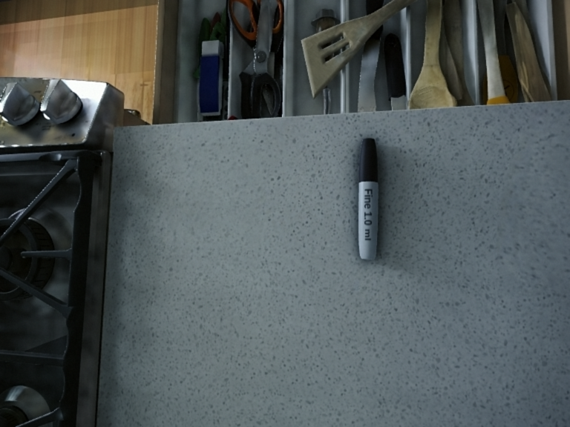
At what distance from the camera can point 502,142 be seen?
1.319 ft

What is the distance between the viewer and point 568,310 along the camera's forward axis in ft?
1.226

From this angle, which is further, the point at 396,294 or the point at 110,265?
the point at 110,265

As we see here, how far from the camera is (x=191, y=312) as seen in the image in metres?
0.456

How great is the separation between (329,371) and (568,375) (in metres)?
0.243

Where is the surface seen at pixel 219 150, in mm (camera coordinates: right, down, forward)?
(-85, -82, 469)

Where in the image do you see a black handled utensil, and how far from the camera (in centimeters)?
(392,55), 56.4 centimeters

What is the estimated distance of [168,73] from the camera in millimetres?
598

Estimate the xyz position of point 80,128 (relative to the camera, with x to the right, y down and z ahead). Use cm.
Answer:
(-27.3, -11.3, 48.2)

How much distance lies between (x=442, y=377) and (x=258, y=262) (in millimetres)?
241

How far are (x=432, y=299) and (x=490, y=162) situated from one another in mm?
166

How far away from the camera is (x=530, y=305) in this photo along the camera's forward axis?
0.381m

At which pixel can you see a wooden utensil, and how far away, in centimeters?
[532,84], 50.0 centimeters

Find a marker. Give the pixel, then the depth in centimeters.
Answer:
(367,154), 41.1 centimeters

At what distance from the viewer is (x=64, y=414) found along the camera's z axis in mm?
427

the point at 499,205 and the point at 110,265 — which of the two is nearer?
the point at 499,205

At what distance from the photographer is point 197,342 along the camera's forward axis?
0.451 m

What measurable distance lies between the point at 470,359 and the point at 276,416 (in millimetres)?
227

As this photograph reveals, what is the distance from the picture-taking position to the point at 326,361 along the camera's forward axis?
0.417 metres

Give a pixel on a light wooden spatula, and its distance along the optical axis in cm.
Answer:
(369,25), 54.8 cm

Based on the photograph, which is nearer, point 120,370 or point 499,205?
point 499,205
